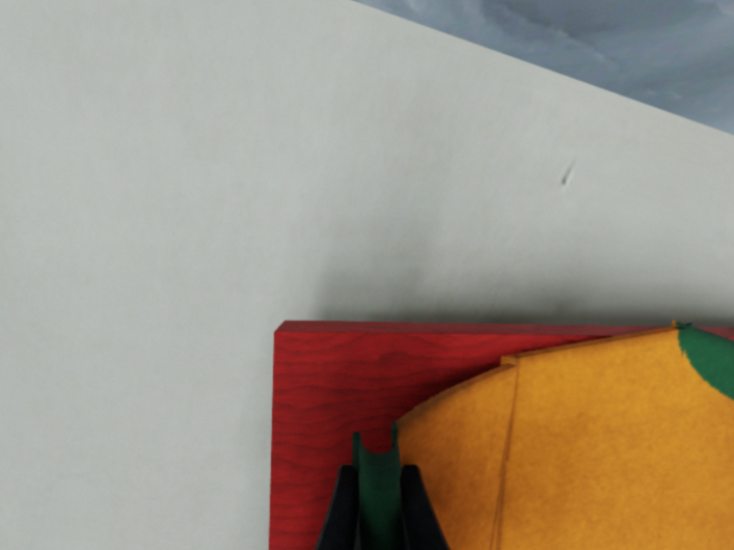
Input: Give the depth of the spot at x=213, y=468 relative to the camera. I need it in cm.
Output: 19.4
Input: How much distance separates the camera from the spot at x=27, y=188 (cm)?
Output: 17.1
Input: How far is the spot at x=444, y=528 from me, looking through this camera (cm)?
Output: 10.6
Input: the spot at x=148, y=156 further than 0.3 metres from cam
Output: No.
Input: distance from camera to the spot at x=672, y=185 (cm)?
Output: 20.8
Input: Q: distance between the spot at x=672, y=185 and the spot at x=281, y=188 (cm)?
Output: 29.5
